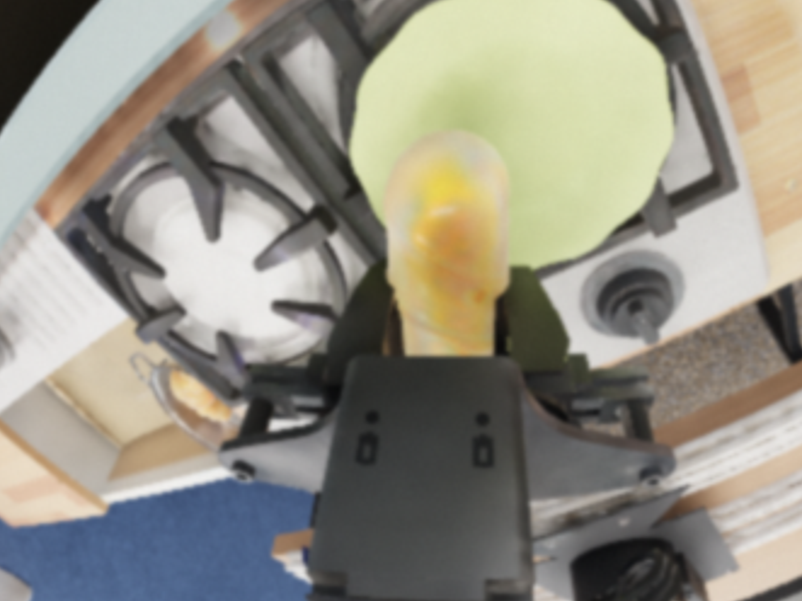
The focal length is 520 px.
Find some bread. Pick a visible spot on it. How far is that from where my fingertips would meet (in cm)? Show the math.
Where the fingertips would meet: pixel (451, 291), depth: about 15.5 cm
Bread: pixel (432, 229), depth: about 11.7 cm
Forward = object depth - fingertip depth = 11.7 - 15.5 = -3.8 cm
Right of the fingertips: about -0.3 cm
Down from the fingertips: about -1.8 cm
Total distance = sqrt(forward^2 + right^2 + down^2) = sqrt((-3.8)^2 + (-0.3)^2 + (-1.8)^2) = 4.2 cm
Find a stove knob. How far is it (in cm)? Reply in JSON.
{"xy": [650, 292], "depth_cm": 21.1}
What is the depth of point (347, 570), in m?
0.053
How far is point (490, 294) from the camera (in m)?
0.130
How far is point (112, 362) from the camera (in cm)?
41.2
